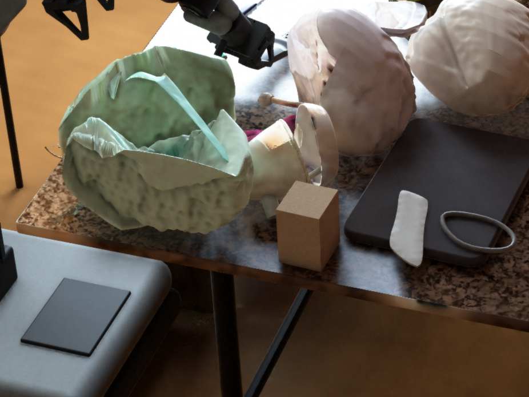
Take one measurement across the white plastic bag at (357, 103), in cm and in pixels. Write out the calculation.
Actual size: about 24.3 cm
Opposite edges: (356, 9), (359, 156)
Size in the image = sqrt((359 - 356)^2 + (156 - 9)^2) = 147 px
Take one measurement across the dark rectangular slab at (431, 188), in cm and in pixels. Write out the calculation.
Actual size: about 23.2 cm
Opposite edges: (374, 175), (514, 207)
Size in the image = sqrt((514 - 374)^2 + (207 - 175)^2) = 144 px
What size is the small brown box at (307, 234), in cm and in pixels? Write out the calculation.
Actual size: about 13.0 cm
Opposite edges: (306, 183), (309, 269)
Size in the image = sqrt((309 - 306)^2 + (269 - 183)^2) = 86 px
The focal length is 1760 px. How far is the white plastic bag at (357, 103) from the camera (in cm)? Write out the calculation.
Depth = focal length * actual size / size in the image = 1760 * 24.3 / 147 = 290.9 cm
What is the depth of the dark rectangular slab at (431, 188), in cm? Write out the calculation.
Depth = focal length * actual size / size in the image = 1760 * 23.2 / 144 = 283.6 cm
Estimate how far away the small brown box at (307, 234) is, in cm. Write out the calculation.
Depth = focal length * actual size / size in the image = 1760 * 13.0 / 86 = 266.0 cm
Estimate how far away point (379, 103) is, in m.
2.84
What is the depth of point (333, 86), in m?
2.84
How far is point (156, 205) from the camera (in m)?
2.68
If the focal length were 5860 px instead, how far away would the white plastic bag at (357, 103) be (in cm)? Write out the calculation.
Depth = focal length * actual size / size in the image = 5860 * 24.3 / 147 = 968.7 cm
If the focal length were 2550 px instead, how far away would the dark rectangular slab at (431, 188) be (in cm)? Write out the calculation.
Depth = focal length * actual size / size in the image = 2550 * 23.2 / 144 = 410.8 cm
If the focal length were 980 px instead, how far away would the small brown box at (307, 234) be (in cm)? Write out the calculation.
Depth = focal length * actual size / size in the image = 980 * 13.0 / 86 = 148.1 cm
